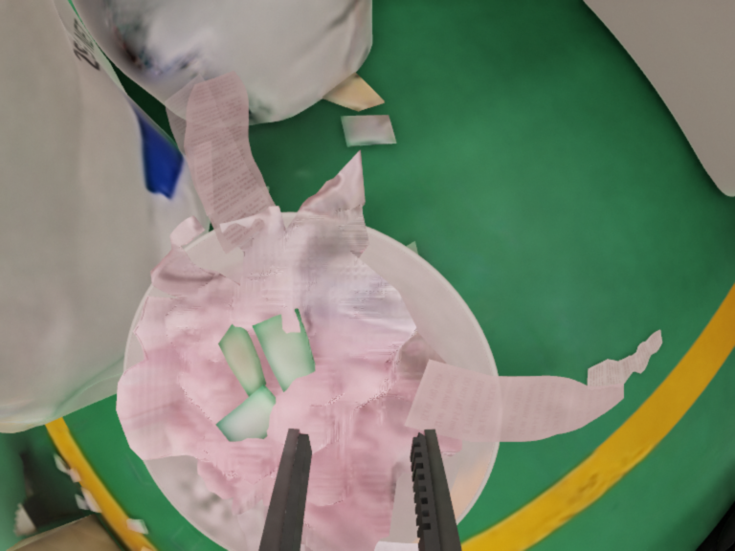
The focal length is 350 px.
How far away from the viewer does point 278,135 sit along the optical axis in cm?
23.3

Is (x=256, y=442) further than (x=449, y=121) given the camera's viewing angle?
No

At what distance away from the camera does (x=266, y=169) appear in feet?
0.765

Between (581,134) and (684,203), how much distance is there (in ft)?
0.385

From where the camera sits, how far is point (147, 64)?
0.517ft

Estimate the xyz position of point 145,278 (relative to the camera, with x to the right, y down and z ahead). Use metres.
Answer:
(-0.135, 0.002, 0.181)

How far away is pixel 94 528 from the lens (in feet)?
0.756

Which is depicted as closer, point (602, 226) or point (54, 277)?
point (54, 277)

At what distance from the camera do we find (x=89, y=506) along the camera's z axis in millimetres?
244

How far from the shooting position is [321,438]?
5.14 inches

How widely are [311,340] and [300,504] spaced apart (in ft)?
0.281

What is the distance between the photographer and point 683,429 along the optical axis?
19.6cm

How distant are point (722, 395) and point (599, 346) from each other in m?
0.185

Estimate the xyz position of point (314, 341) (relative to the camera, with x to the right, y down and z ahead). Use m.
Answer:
(-0.025, 0.031, 0.158)

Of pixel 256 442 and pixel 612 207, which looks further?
pixel 612 207

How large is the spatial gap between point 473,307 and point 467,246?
40 mm

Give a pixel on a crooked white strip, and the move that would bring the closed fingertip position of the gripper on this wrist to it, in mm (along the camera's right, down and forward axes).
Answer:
(616, 369), offset (188, 15, 101)

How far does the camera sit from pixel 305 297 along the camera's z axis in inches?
6.00
